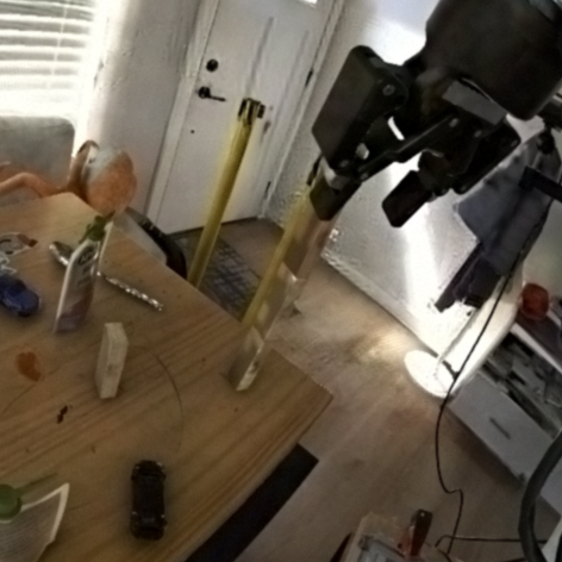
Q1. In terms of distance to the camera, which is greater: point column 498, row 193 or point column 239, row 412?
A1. Point column 498, row 193 is farther.

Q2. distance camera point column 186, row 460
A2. It's 0.366 metres away.

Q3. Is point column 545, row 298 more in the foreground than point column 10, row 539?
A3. nope

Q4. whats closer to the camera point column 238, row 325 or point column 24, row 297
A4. Point column 24, row 297, I think.

